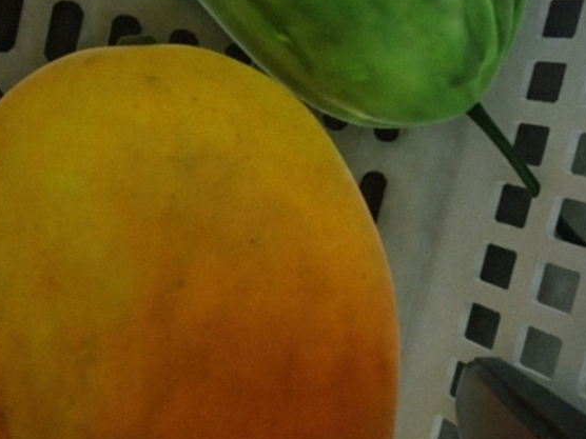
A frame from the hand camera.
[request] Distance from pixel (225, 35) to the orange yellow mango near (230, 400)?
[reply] 70 mm
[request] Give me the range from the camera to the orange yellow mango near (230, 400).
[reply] 114 mm
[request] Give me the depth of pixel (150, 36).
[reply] 127 mm
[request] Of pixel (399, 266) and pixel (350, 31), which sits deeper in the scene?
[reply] pixel (399, 266)
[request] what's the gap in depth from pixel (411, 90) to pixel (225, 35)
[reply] 28 mm
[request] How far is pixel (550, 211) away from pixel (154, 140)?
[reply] 69 mm
